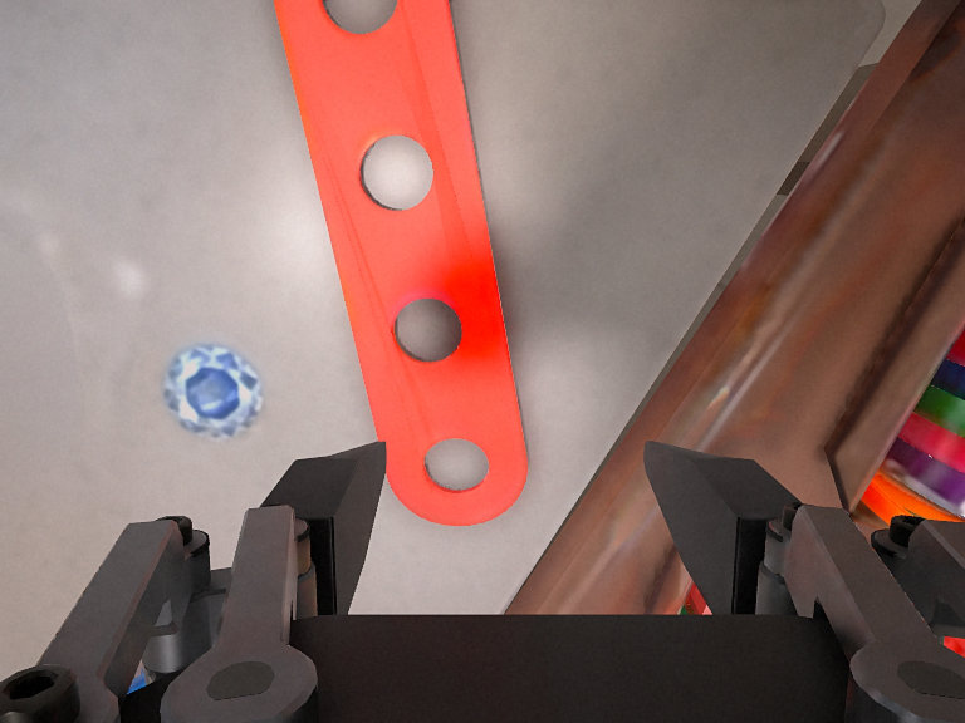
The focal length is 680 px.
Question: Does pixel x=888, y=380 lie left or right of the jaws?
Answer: right

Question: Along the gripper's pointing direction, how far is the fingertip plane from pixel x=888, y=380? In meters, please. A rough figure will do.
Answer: 0.05

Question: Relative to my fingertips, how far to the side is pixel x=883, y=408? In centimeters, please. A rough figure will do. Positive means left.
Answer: -12

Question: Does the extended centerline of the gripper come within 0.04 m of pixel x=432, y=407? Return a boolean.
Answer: true

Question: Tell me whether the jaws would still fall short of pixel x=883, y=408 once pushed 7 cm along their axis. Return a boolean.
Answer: false

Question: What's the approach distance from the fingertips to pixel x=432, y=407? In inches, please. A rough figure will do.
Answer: 3

